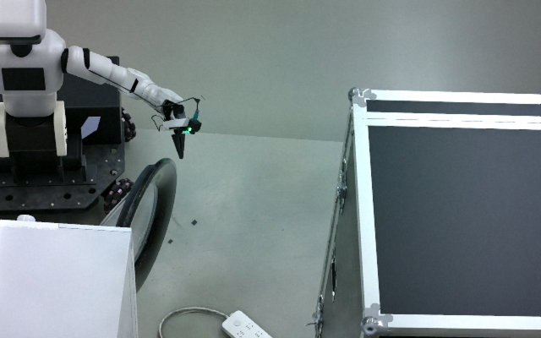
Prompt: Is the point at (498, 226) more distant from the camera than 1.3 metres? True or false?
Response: true

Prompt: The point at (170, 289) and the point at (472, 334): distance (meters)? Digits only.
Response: 1.68

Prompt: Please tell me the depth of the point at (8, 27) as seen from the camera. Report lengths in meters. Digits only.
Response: 3.58

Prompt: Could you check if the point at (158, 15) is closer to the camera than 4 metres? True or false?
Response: false

